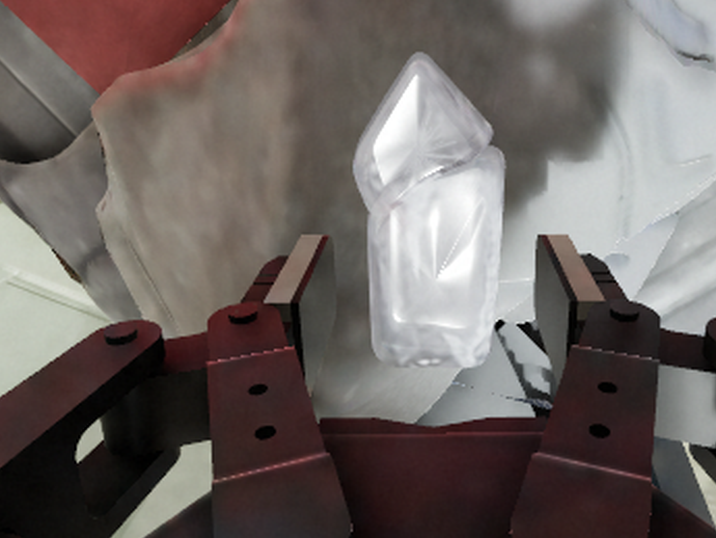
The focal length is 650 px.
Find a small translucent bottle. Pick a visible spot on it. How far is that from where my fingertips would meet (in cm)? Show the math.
Where the fingertips would meet: pixel (434, 279), depth ~ 15.4 cm
Small translucent bottle: pixel (428, 314), depth ~ 17.6 cm
Ahead = object depth - fingertip depth = 17.6 - 15.4 = 2.2 cm
Right of the fingertips ~ -0.2 cm
Down from the fingertips ~ 1.2 cm
Distance = sqrt(ahead**2 + right**2 + down**2) = sqrt(2.2**2 + (-0.2)**2 + 1.2**2) = 2.5 cm
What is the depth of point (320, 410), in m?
0.20
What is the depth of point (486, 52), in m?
0.17
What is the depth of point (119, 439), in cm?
10.6
